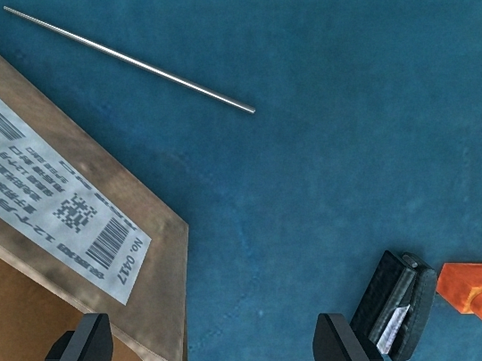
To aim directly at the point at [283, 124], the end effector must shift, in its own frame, up.
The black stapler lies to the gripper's right.
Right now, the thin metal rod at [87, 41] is 192 millimetres from the gripper tips.
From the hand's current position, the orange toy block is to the right.
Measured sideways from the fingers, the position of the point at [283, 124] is 57 millimetres right.
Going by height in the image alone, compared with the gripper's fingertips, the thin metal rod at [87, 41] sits higher.
